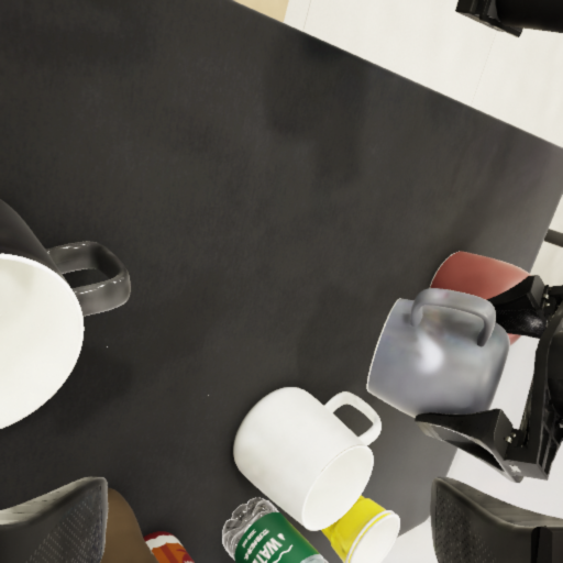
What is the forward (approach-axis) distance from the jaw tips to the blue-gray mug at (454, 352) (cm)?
21.7 cm
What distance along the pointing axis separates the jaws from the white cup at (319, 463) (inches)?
10.1 in
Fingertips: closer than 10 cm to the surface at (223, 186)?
no
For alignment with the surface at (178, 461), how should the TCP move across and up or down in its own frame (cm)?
8.0 cm left, 8.8 cm down
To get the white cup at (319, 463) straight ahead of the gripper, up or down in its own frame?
down
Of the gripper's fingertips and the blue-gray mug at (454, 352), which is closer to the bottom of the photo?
the gripper's fingertips
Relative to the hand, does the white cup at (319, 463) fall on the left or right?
right
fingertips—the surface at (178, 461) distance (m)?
0.301 m
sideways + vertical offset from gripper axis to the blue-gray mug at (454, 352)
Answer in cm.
12.5 cm right, 1.2 cm up
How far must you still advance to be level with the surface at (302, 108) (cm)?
23.0 cm
